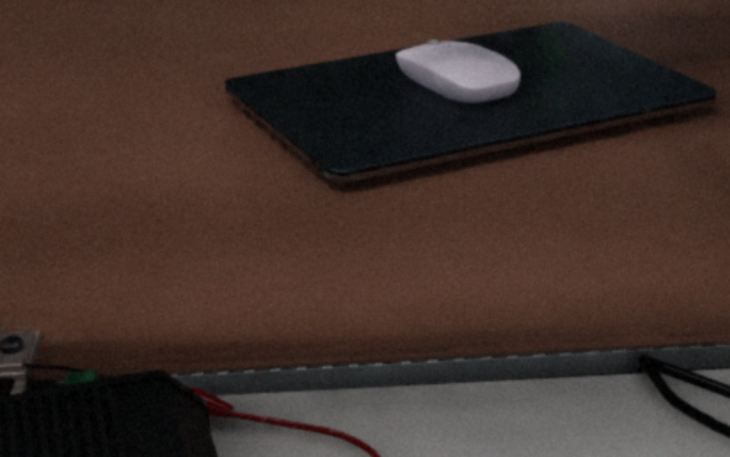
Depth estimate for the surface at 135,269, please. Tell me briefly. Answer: Its depth is about 83.2 cm.
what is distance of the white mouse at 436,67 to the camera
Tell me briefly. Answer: Roughly 102.7 cm.
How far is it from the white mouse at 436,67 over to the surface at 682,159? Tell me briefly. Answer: They're about 18.9 cm apart.
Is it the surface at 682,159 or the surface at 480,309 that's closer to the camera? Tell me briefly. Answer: Looks like the surface at 480,309.
